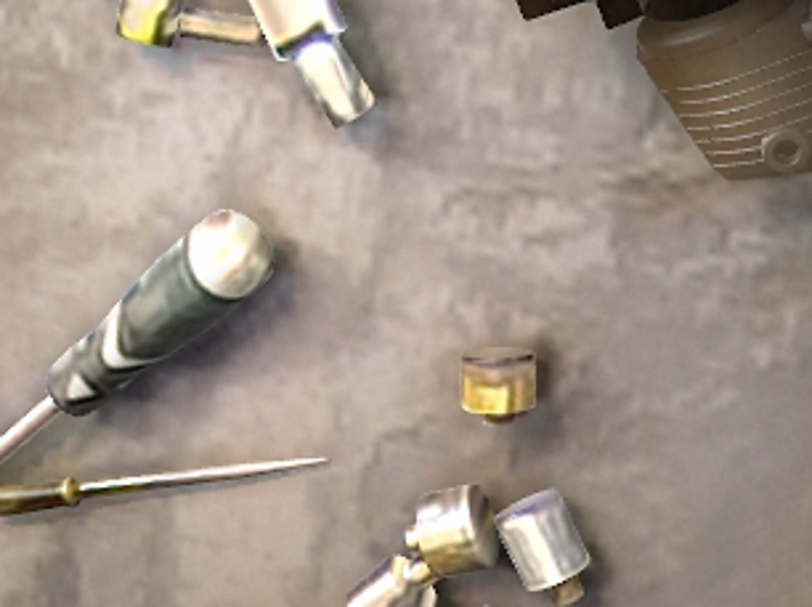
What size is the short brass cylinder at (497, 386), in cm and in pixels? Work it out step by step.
Actual span ≈ 2.8 cm
Opposite edges: (497, 347), (497, 426)
Apparent span = 426 - 347 = 79 px
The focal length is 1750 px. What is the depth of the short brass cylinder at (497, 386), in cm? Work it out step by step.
Distance = focal length * actual span / apparent span = 1750 * 2.8 / 79 = 62.0 cm
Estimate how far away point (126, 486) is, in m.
0.686
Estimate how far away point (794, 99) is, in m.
0.536
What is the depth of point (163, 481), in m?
0.682
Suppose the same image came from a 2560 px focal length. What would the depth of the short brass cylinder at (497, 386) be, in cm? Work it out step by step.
Distance = focal length * actual span / apparent span = 2560 * 2.8 / 79 = 90.7 cm
